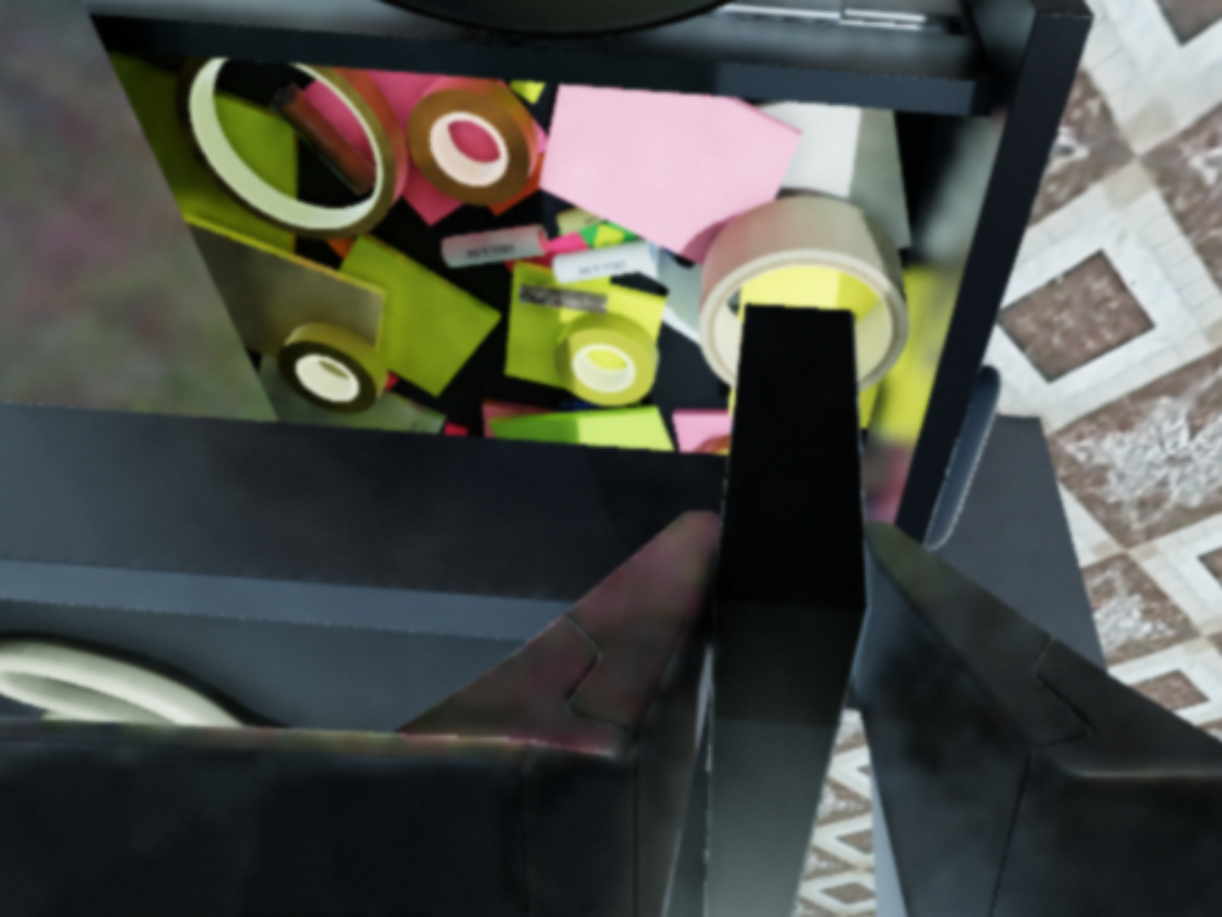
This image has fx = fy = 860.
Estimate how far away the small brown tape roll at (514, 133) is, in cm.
39.4
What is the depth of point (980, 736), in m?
0.065
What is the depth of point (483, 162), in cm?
38.6
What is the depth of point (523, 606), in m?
0.123
